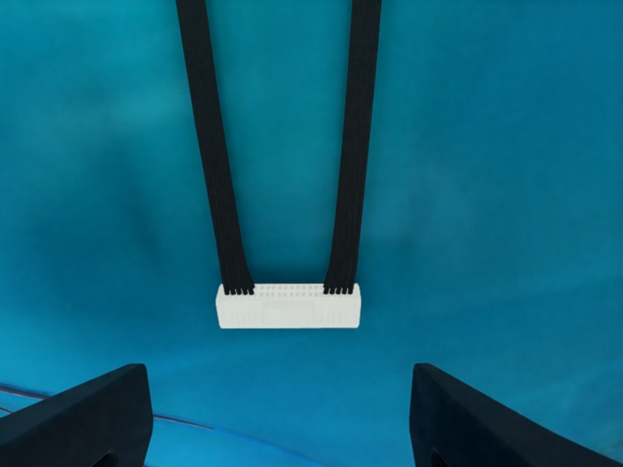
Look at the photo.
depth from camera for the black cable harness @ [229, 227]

roughly 0.084 metres

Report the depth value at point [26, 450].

roughly 0.048 metres

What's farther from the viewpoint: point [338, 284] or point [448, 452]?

point [338, 284]

